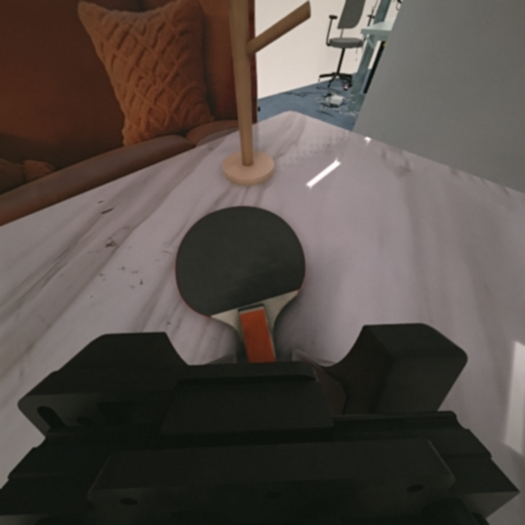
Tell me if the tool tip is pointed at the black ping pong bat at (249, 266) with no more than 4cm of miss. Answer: no
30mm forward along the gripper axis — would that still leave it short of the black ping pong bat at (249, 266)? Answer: yes
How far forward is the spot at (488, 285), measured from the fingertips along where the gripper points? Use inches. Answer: 2.0in forward.
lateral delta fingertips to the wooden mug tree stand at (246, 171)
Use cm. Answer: Best guess: 2.4cm left.
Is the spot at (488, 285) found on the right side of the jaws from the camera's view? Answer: yes
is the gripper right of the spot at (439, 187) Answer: no
